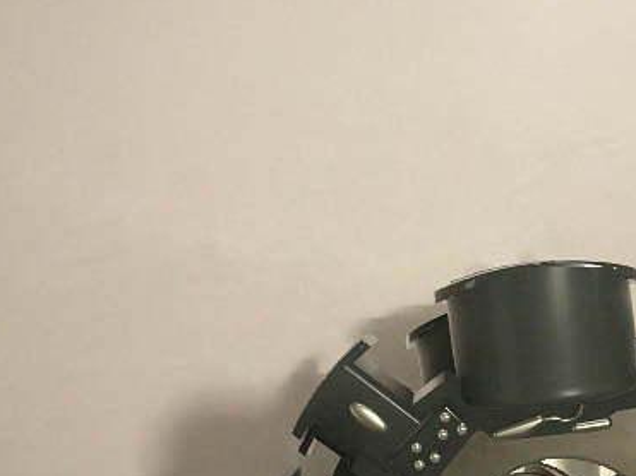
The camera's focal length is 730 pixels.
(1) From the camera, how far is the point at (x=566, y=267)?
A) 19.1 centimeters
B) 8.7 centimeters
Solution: B
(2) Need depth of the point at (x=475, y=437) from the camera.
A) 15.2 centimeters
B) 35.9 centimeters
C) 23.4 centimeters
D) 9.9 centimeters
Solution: D
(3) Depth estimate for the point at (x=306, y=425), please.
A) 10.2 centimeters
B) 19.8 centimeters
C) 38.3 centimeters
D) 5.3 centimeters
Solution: A
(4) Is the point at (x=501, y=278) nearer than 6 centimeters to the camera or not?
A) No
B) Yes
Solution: A
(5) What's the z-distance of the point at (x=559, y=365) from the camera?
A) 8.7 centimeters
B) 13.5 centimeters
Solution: A
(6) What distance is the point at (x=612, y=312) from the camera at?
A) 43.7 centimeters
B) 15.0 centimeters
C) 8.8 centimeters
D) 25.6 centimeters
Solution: C
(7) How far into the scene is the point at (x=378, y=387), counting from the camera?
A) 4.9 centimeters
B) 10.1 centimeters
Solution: B
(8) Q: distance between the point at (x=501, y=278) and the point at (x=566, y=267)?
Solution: 0.8 centimeters
